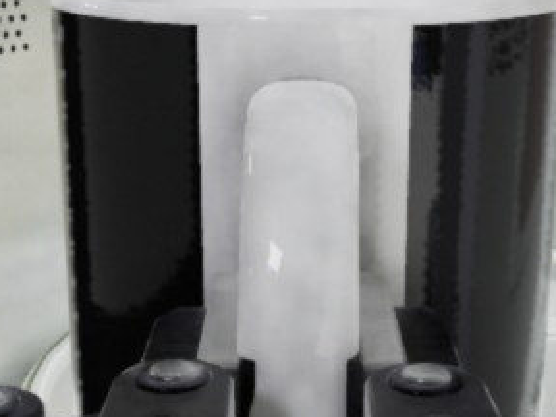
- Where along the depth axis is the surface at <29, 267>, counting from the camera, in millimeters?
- 385 mm
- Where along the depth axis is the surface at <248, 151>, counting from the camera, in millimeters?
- 132 mm
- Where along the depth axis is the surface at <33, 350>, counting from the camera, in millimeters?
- 391 mm
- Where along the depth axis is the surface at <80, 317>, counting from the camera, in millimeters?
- 183 mm
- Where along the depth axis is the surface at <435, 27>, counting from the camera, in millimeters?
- 153 mm
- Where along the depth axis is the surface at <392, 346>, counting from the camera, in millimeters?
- 128 mm
